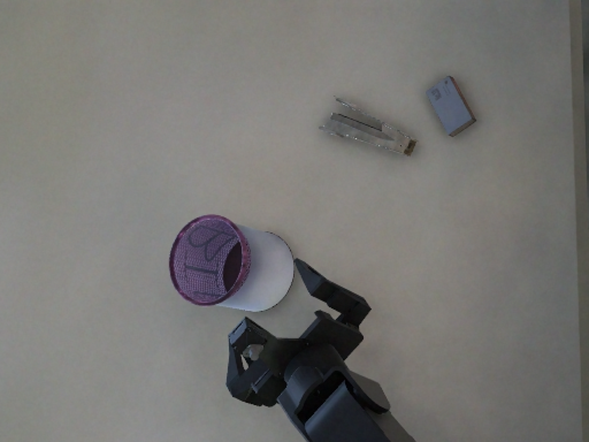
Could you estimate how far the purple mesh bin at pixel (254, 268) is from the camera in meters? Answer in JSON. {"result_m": 1.82}
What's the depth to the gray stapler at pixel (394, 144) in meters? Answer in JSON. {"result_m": 1.83}
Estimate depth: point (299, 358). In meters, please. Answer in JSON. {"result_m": 1.74}
